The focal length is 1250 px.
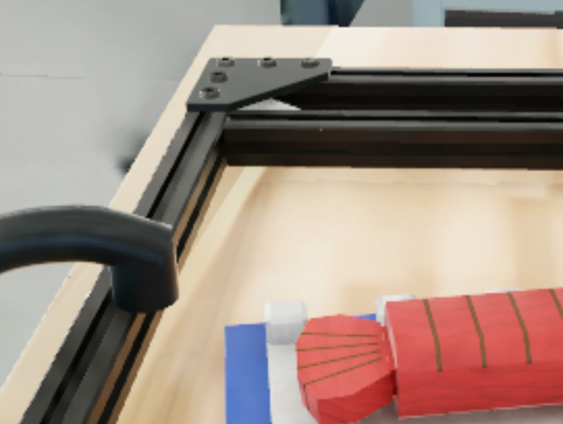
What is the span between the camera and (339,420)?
13.86 inches

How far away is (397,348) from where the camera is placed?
0.35m

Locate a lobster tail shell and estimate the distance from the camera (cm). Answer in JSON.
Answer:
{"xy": [478, 343], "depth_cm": 35.3}

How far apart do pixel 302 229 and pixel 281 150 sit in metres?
0.06

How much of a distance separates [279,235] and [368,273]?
0.05 meters

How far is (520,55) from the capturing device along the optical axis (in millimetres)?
670

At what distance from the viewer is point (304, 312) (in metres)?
0.41

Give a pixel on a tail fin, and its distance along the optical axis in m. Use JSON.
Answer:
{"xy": [362, 354], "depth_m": 0.365}

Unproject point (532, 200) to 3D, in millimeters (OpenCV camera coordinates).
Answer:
(105, -5, 515)

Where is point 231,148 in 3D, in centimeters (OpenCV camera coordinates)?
(-2.2, -2.8, 56.1)

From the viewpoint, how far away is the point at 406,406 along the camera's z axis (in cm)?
35.6

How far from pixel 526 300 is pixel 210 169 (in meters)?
0.19

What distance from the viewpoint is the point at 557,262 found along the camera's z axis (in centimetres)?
46.7

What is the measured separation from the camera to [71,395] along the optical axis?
38.2cm

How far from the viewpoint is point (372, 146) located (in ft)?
1.80
